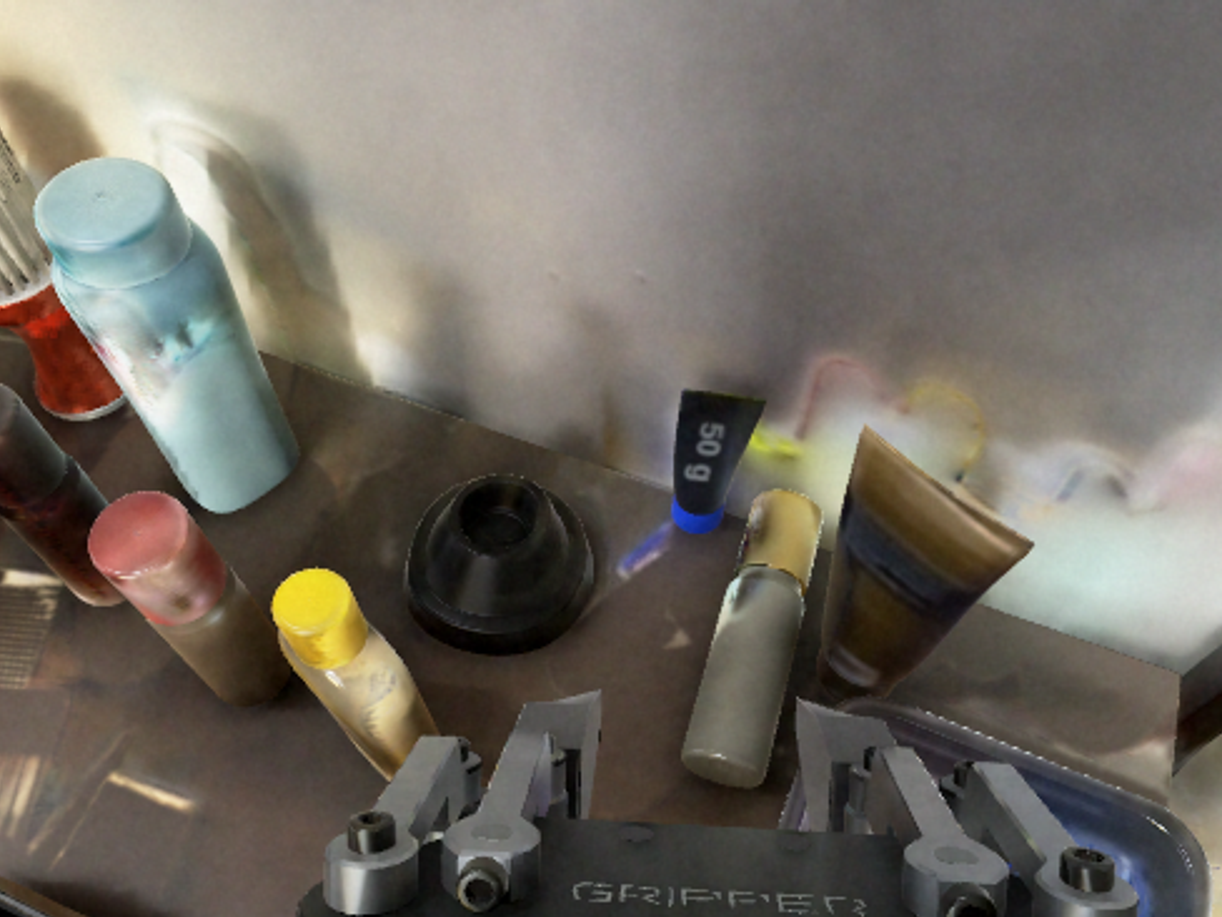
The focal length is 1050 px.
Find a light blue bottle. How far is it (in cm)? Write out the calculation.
Location: (164, 359)
Edges: (128, 397), (245, 319)
Size in the image = sqrt((245 - 128)^2 + (397 - 319)^2) = 141 px
True size: about 5.3 cm
Depth = focal length * true size / size in the image = 1050 * 5.3 / 141 = 39.5 cm
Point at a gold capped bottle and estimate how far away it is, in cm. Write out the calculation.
Location: (754, 647)
Edges: (718, 782), (772, 568)
Size in the image = sqrt((772 - 718)^2 + (782 - 568)^2) = 221 px
True size: about 8.5 cm
Depth = focal length * true size / size in the image = 1050 * 8.5 / 221 = 40.4 cm
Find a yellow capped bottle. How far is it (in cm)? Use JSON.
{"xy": [386, 687], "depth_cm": 32.7}
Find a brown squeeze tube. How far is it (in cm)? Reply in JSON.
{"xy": [880, 607], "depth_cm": 35.4}
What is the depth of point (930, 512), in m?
0.317
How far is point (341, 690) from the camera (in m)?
0.321
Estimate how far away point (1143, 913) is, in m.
0.363
